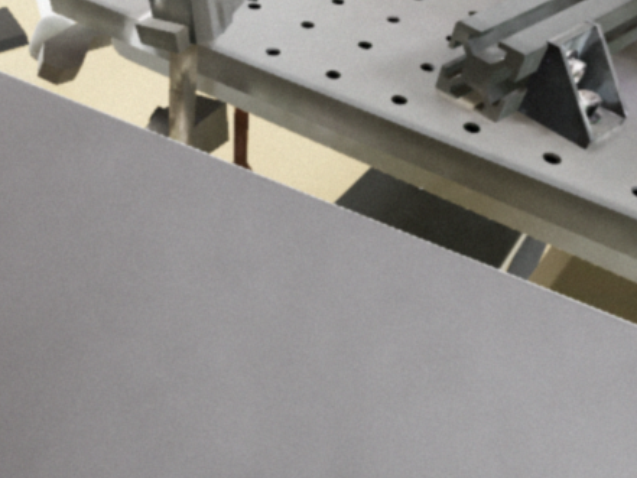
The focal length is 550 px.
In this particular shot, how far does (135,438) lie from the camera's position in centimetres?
13.0

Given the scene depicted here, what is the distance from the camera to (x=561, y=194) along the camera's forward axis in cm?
20.5

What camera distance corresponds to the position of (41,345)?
0.466 feet

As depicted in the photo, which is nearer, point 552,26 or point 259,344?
point 259,344

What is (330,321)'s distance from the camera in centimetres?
15.9

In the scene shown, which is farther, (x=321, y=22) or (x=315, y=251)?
(x=321, y=22)

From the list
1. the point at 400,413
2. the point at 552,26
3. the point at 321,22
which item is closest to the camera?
the point at 400,413

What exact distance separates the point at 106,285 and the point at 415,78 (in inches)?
6.07

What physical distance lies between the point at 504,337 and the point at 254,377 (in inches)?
2.81

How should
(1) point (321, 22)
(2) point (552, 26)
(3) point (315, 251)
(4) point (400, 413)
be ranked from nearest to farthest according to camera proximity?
(4) point (400, 413) < (3) point (315, 251) < (2) point (552, 26) < (1) point (321, 22)

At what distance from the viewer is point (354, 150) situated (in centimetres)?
26.7

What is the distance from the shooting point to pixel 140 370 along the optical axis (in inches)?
5.57

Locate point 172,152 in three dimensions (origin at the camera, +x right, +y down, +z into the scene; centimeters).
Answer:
(-5.4, -3.2, 19.9)

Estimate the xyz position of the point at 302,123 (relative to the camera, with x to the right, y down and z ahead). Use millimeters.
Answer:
(-9, -57, 272)

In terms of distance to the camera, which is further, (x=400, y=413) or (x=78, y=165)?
(x=78, y=165)

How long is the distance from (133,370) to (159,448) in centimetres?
2.2

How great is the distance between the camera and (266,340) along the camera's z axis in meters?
0.15

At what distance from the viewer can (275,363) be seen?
0.487ft

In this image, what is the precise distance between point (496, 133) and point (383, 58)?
0.202 ft

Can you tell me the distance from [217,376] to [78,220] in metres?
0.07

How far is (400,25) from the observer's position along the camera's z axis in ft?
0.88

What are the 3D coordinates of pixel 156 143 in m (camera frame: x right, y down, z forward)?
(-0.061, -0.036, 0.202)

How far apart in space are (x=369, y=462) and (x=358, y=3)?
22.4cm
